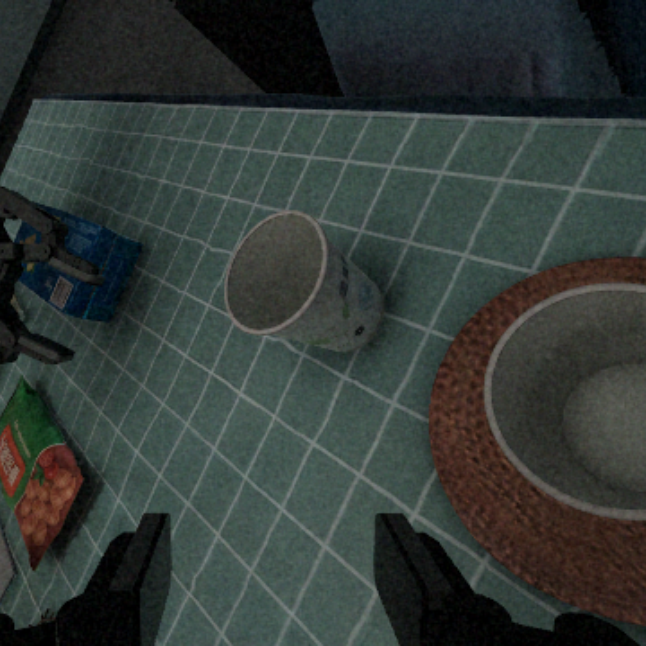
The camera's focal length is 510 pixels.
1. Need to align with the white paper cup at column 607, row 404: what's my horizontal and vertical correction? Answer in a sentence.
It needs 0.147 meters right and 0.019 meters up.
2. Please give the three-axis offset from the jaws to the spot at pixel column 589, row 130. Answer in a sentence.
It's 0.171 meters right, 0.149 meters up and 0.143 meters forward.
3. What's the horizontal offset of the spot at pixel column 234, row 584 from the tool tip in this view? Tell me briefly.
Should be 0.017 meters left.
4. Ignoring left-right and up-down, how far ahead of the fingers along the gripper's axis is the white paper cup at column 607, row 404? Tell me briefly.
Around 0.082 meters forward.
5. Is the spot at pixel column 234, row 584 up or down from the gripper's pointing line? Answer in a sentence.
To aim directly at the spot at pixel column 234, row 584, the end effector must shift, in its own frame, down.
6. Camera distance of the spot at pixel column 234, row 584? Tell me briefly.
Roughly 0.336 meters.
